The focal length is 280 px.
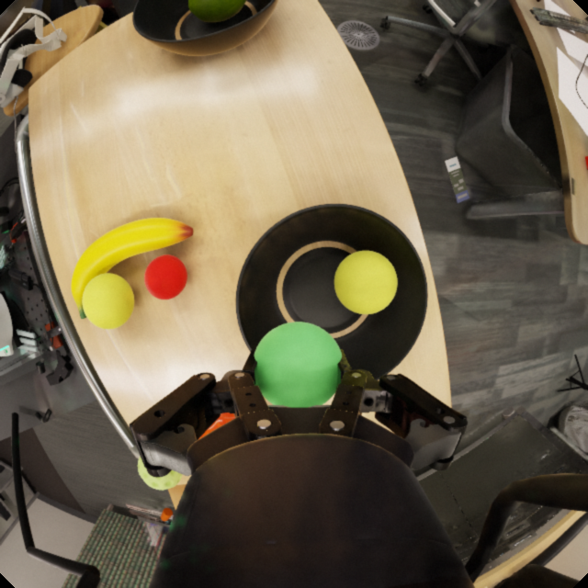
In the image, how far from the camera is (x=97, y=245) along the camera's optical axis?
0.794 feet

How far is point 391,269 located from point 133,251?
252 mm

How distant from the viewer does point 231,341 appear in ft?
0.991

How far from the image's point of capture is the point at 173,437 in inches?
3.68

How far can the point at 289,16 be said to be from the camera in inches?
8.69

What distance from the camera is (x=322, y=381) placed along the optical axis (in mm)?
154

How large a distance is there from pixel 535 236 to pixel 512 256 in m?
0.239

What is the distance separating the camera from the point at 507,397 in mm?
1356

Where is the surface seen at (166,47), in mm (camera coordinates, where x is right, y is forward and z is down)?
(-132, 187, -256)

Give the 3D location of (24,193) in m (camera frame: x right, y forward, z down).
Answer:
(-0.423, 0.271, -0.158)

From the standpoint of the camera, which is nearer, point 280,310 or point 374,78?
point 280,310

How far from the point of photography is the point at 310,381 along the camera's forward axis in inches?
5.98

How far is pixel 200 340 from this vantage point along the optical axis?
30.1 cm

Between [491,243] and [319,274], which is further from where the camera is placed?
[491,243]

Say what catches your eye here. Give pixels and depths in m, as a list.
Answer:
- yellow banana (126, 247): 0.245 m
- yellow ball (99, 302): 0.230 m
- red sphere (166, 285): 0.243 m

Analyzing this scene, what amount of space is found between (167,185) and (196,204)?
0.042 metres

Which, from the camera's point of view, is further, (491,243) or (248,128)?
(491,243)

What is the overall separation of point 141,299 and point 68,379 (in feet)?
1.463
